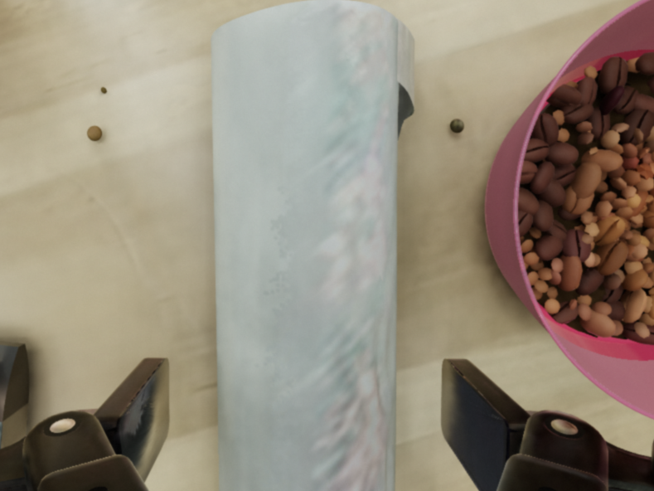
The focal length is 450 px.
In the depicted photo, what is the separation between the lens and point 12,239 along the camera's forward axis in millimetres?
159

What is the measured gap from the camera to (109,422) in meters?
0.09

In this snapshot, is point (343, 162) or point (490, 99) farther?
point (490, 99)

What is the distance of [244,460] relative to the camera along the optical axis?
0.404ft

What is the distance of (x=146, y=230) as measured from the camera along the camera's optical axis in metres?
0.16

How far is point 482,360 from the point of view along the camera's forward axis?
17.6cm

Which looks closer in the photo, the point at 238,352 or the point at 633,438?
the point at 238,352

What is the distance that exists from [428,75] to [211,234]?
0.321 feet

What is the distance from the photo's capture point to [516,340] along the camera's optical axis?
0.18 meters

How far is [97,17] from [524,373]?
0.20m

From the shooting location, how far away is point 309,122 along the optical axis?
110 mm

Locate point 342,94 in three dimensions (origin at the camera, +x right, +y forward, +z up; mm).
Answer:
(4, 110, 37)

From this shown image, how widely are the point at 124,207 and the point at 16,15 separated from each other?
0.263 ft

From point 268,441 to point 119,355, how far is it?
7.9 cm

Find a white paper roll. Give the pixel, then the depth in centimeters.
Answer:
(326, 358), 11.6 centimeters

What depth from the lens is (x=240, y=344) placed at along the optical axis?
12.2 centimetres

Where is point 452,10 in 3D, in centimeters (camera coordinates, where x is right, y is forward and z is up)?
(4.5, 16.4, 8.5)

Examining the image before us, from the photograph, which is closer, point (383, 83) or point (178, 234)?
point (383, 83)
